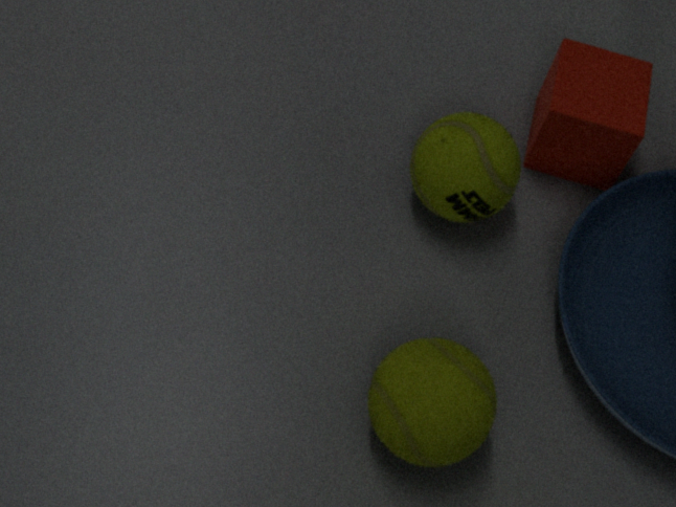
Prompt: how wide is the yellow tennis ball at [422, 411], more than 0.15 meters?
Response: No.

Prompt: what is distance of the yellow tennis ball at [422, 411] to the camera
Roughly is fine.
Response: 0.45 meters.

